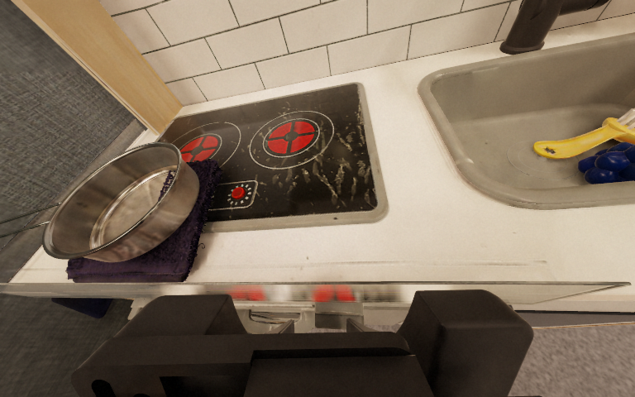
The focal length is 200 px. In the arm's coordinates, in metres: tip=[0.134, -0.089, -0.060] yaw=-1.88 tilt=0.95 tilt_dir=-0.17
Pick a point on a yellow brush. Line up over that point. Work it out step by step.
Yellow brush: at (623, 129)
Spot straight below the gripper: (323, 325)
Gap right in the image ≈ 0.297 m
Gap up in the image ≈ 0.146 m
Image right, in the arm's axes = (cos(yaw), sin(yaw)) = (cos(-1.88), sin(-1.88)) = (-0.304, -0.953)
Image up, in the arm's axes = (-sin(yaw), cos(yaw)) = (0.953, -0.304)
Move = gap right × image right + gap up × image up = 0.297 × (-0.304, -0.953) + 0.146 × (0.953, -0.304) = (0.049, -0.327) m
New position = tip + move = (0.134, -0.089) + (0.049, -0.327) = (0.183, -0.416) m
Length of the move = √(0.049² + (-0.327)²) = 0.331 m
Lined up before the move (within 0.02 m)? 0.331 ≥ 0.02, so no
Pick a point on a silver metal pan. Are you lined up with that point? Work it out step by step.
Silver metal pan: at (116, 227)
Spot straight below the gripper: (323, 325)
Gap right in the image ≈ -0.154 m
Gap up in the image ≈ 0.068 m
Image right, in the arm's axes = (cos(yaw), sin(yaw)) = (cos(-1.88), sin(-1.88)) = (-0.304, -0.953)
Image up, in the arm's axes = (-sin(yaw), cos(yaw)) = (0.953, -0.304)
Move = gap right × image right + gap up × image up = -0.154 × (-0.304, -0.953) + 0.068 × (0.953, -0.304) = (0.112, 0.126) m
New position = tip + move = (0.134, -0.089) + (0.112, 0.126) = (0.246, 0.037) m
Length of the move = √(0.112² + 0.126²) = 0.169 m
Lined up (within 0.02 m)? 0.169 ≥ 0.02, so no
